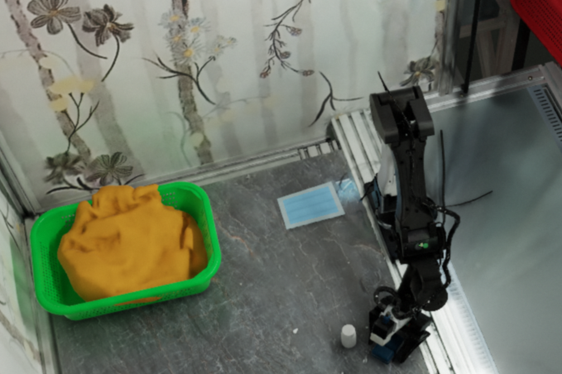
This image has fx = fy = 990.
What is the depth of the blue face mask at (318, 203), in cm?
221.5
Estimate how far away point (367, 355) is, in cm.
199.3
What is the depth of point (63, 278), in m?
2.124
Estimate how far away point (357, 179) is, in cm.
222.0
